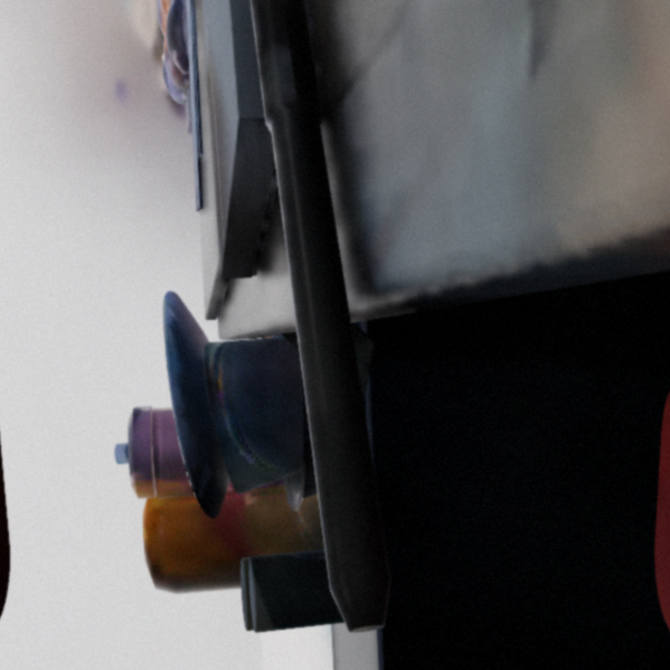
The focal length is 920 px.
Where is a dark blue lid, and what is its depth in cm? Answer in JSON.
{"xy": [189, 396], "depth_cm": 74.5}
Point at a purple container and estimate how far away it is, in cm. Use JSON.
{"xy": [139, 449], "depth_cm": 102.7}
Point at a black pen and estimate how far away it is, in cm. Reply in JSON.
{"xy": [328, 430], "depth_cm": 13.5}
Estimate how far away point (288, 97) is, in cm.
15.9
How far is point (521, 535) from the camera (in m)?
0.680
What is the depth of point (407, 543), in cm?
66.3
